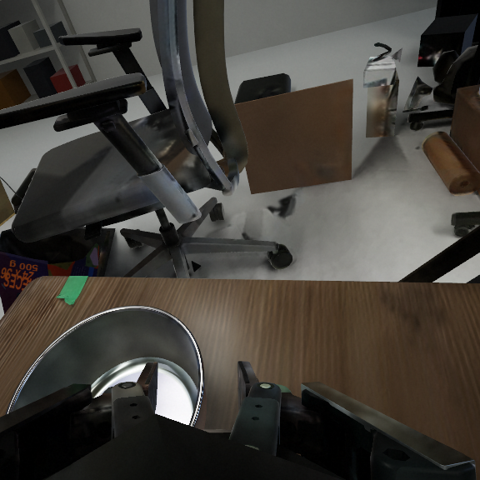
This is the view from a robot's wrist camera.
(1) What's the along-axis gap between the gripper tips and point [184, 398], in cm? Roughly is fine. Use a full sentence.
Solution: The approach depth from the fingertips to point [184, 398] is about 5 cm.
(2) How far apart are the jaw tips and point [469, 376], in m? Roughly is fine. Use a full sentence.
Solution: Point [469, 376] is located 0.15 m from the end effector's fingertips.
